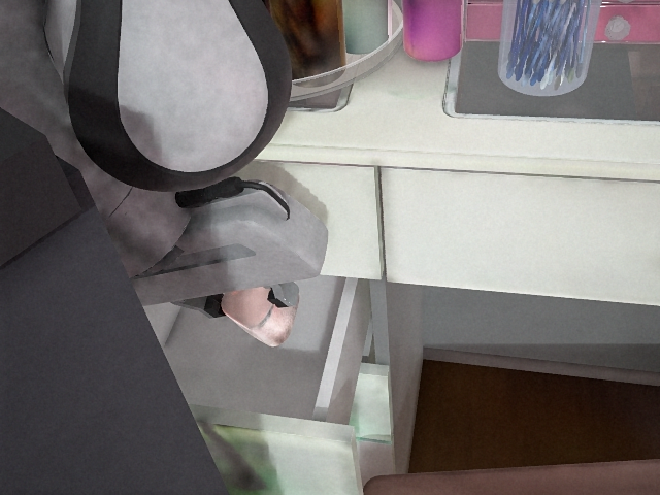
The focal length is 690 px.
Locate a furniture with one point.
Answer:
[460,212]

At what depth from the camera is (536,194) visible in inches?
19.37

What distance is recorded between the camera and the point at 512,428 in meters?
1.15

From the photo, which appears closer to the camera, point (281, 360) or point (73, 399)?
point (73, 399)

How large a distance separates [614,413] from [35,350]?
1.13 metres

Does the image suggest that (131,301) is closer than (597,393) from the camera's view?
Yes

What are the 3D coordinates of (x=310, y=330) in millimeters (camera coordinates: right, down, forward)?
(-20, 88, 723)

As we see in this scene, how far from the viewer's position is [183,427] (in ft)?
0.95

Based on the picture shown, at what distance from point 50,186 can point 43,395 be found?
0.08 m

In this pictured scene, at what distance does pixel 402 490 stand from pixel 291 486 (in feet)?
0.44

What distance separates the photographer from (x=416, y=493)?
2.146 ft

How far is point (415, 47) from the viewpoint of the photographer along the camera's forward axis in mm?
556

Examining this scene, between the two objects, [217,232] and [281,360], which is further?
[281,360]

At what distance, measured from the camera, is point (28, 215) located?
0.559ft

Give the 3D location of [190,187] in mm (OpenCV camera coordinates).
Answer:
(-65, -28, 319)

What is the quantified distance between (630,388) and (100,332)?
3.756ft

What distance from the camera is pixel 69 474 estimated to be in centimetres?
24.7

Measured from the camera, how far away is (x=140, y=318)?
0.790ft
